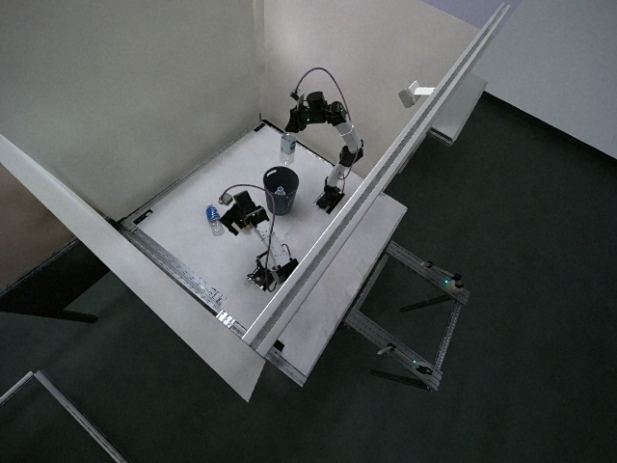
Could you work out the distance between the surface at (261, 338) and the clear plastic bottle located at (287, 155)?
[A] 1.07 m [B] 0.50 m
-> A
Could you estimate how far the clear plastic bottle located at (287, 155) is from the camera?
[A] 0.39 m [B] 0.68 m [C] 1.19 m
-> C
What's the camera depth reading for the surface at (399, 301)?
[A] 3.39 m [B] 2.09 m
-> B
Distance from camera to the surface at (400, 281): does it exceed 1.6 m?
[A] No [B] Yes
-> B
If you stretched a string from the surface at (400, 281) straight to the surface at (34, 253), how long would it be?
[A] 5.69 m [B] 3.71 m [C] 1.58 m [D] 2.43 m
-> D
